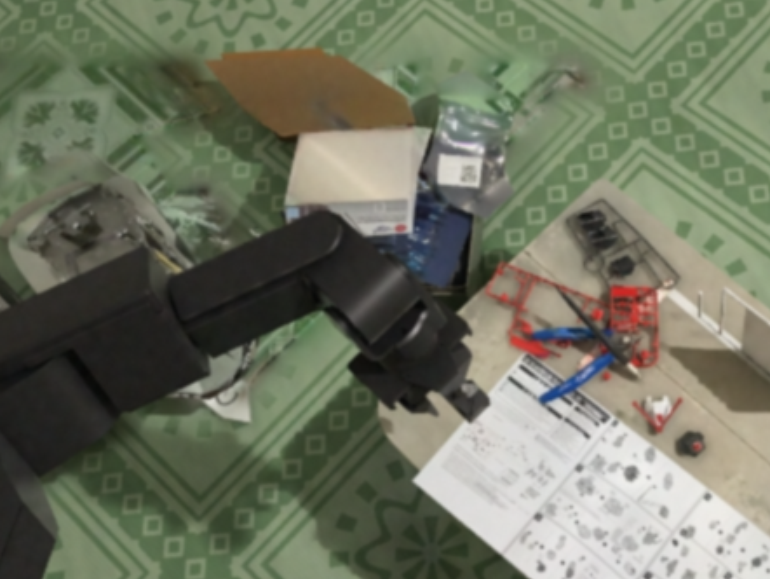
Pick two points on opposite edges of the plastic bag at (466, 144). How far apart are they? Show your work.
Physical size: about 9.7 cm
Opposite edges: (432, 144), (504, 144)
Size in the image = 504 - 432 = 72 px
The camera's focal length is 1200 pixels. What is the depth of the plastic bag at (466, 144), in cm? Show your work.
Distance from the camera = focal length * physical size / size in the image = 1200 * 9.7 / 72 = 161.7 cm
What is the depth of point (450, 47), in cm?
173.3
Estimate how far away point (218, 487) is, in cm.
151.7
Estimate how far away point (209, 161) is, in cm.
171.0
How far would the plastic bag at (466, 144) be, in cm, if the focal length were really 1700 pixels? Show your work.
Distance from the camera = focal length * physical size / size in the image = 1700 * 9.7 / 72 = 229.0 cm
